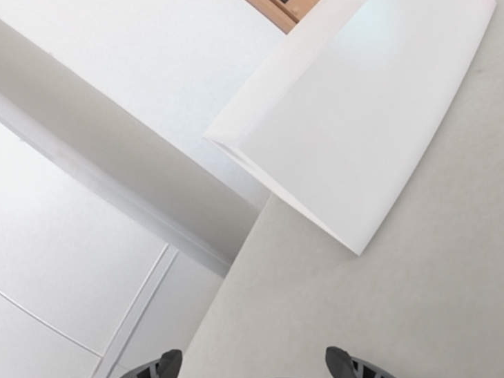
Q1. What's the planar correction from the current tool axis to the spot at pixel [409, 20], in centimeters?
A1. 13.0 centimeters to the right, 23.1 centimeters up

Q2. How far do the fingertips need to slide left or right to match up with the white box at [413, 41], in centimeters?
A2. 13.3 centimeters to the right

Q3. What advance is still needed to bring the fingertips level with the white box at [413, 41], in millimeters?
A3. 94 millimeters

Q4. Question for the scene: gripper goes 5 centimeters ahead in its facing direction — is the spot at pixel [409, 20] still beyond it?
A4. yes

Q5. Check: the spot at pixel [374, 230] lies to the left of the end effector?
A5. no

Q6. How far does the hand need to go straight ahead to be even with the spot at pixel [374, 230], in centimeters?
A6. 9.2 centimeters

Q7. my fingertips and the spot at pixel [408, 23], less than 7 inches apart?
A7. no

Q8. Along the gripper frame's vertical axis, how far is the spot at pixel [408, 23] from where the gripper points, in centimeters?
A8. 22.8 centimeters up

